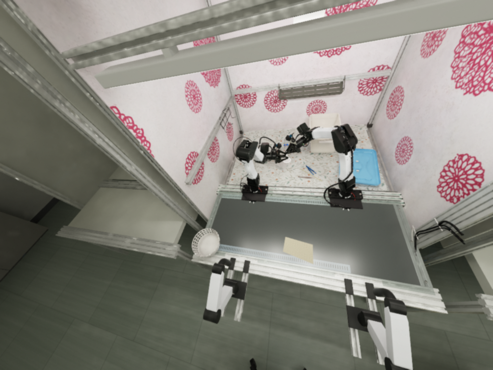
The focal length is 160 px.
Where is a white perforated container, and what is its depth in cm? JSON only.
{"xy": [209, 246], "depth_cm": 106.2}
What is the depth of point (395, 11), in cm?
25.3
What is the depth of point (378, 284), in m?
0.782
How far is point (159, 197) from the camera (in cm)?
97.1
